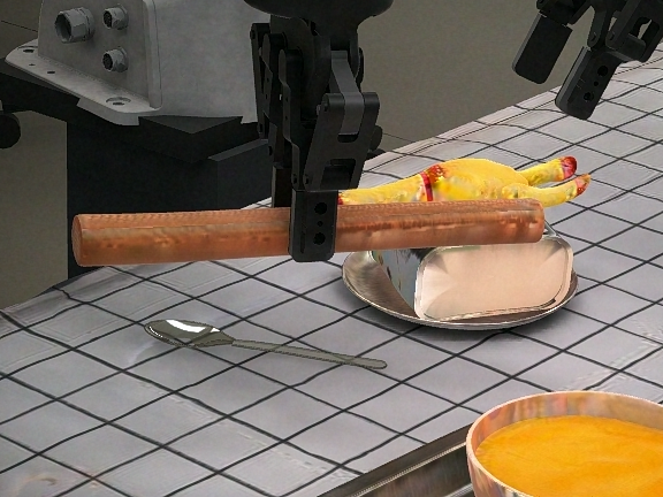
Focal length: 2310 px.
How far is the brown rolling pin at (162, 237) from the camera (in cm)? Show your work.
Real size ≈ 10.5 cm
Endpoints: (72, 240), (288, 233)
Apparent size = sqrt((288 - 72)^2 + (240 - 233)^2) = 216 px
Depth = focal length * real size / apparent size = 2310 * 10.5 / 216 = 112.3 cm
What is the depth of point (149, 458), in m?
1.132
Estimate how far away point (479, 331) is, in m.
1.294
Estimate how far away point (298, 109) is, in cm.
110.0
